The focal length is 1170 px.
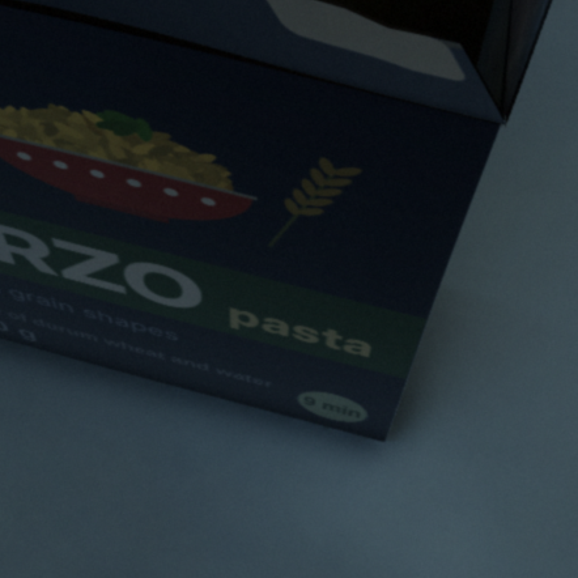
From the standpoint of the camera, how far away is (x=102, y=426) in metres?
0.262

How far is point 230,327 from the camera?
0.748 ft

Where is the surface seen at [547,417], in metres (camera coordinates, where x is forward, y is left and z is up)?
(0.266, -0.058, -0.029)

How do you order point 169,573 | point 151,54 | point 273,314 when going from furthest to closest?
point 169,573, point 273,314, point 151,54

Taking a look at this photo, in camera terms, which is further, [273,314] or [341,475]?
[341,475]

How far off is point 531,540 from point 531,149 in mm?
100

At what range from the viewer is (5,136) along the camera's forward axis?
18.4 centimetres

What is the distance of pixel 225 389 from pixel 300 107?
0.370 ft

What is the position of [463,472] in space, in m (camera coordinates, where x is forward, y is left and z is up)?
(0.260, -0.039, -0.041)

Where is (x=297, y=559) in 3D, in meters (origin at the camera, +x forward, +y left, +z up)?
(0.250, -0.002, -0.058)

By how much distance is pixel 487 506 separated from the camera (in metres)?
0.256

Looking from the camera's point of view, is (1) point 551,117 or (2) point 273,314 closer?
(2) point 273,314

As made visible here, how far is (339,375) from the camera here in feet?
0.771

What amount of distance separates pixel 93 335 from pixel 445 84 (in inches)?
5.13

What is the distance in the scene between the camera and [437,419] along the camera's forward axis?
0.265 metres

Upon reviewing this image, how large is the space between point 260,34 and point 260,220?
0.159 ft

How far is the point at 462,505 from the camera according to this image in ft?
0.841

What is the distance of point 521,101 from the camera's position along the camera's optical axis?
30.3 centimetres

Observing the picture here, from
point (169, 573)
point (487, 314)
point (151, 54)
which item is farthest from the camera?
point (487, 314)

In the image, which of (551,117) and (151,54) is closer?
(151,54)

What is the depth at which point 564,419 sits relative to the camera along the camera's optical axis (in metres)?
0.266

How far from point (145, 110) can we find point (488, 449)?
130mm

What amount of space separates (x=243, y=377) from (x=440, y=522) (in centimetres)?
5.3
